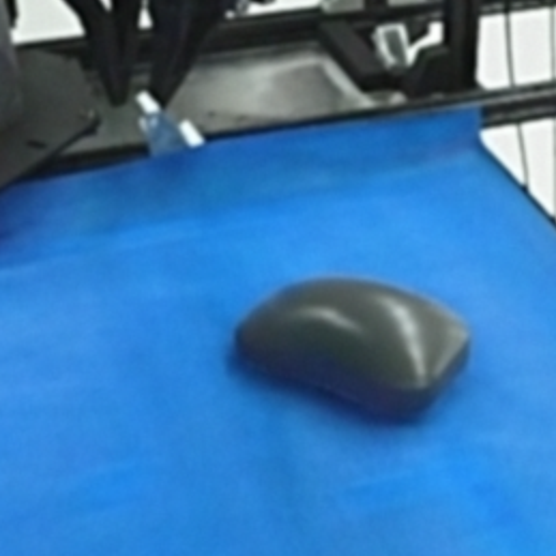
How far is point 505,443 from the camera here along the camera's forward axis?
0.521 m

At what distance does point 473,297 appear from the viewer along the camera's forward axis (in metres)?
0.608

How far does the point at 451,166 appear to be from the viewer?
71.8cm

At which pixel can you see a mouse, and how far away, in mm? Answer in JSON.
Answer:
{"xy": [288, 335], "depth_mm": 547}

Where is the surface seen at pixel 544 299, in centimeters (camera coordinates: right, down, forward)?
(13.2, 1.1, 60.4)

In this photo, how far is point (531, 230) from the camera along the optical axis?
0.657 metres

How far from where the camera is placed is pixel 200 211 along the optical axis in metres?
0.683

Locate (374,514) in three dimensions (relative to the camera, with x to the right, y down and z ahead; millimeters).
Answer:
(38, 92, 491)

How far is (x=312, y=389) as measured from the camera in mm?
554

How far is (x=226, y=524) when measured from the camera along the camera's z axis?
490 millimetres

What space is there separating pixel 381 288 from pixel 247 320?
0.064 metres

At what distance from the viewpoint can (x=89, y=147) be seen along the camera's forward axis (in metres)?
0.753
